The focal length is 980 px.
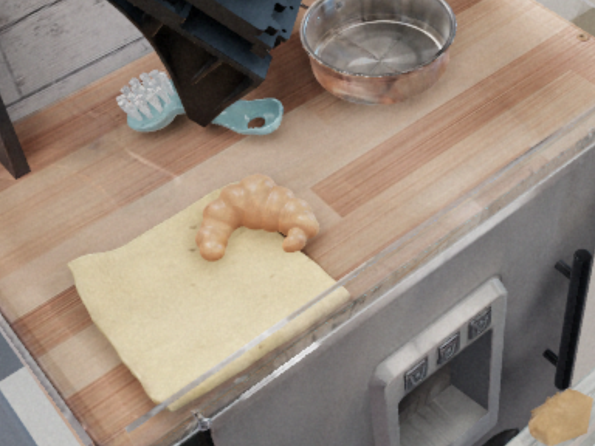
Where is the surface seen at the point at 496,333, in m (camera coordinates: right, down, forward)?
(0.139, 0.078, 0.674)

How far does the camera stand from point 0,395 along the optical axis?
27.6 centimetres

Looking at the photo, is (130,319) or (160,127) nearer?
(130,319)

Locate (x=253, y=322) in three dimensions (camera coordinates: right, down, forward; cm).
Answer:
(-2.1, 4.9, 48.9)

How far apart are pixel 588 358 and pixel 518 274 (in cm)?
30.2

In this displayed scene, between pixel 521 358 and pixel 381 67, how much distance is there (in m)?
0.277

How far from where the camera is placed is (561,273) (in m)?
0.693

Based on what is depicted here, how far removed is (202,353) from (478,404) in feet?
1.117

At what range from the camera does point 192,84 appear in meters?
0.558

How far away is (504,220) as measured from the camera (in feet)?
1.985

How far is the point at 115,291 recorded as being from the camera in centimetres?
51.5

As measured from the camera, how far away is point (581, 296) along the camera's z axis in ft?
2.265

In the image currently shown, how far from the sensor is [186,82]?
22.01 inches

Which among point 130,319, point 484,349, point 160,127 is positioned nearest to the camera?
point 130,319

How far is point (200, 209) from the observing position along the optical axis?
54.3 cm

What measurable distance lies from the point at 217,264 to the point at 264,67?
10.7cm
